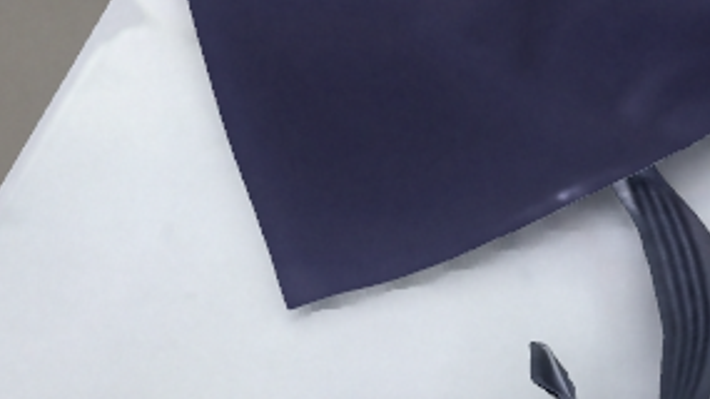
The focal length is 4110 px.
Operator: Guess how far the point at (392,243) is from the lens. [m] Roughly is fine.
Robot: 1.3
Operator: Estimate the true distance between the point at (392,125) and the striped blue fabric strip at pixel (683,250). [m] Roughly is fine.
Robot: 0.1
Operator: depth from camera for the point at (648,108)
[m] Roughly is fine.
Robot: 1.3
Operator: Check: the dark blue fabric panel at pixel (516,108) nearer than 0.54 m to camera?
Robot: no
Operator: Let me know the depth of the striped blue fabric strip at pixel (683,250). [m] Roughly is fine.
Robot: 1.3
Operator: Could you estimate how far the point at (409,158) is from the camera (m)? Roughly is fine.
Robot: 1.3
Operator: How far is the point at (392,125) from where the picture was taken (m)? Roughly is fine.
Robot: 1.3
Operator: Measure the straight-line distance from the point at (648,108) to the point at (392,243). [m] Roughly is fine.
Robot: 0.1
